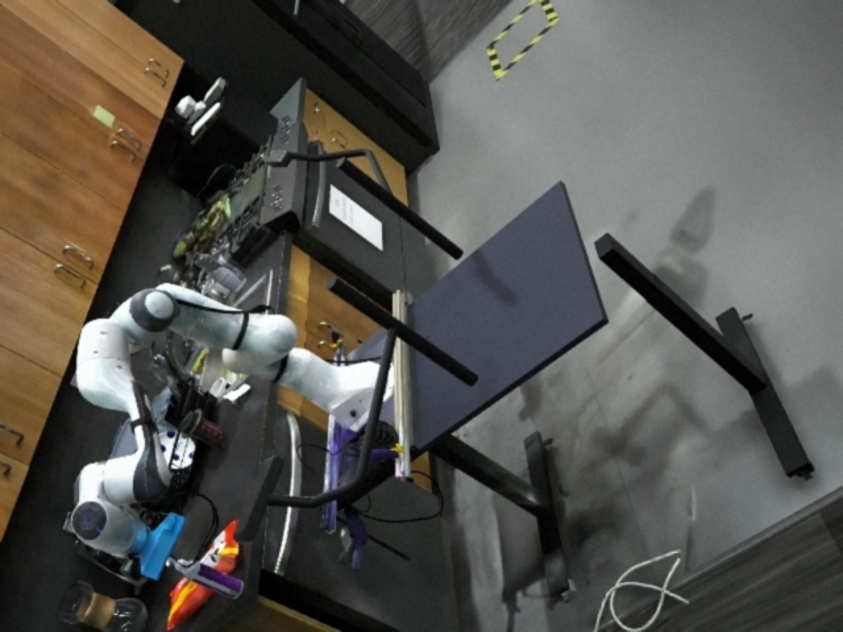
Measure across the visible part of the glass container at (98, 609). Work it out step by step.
Real span ≈ 23.8 cm
Endpoints: (63, 598), (144, 624)
Span in the image = √((144 - 63)² + (624 - 598)²) = 85 px
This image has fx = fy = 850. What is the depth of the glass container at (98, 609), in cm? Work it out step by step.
Depth = focal length × real span / span in the image = 850 × 23.8 / 85 = 238.0 cm
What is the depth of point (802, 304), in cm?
240.2
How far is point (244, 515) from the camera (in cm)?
159.3
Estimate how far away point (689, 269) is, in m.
2.819
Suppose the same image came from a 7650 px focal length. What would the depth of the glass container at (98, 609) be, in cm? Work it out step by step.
Depth = focal length × real span / span in the image = 7650 × 23.8 / 85 = 2142.0 cm
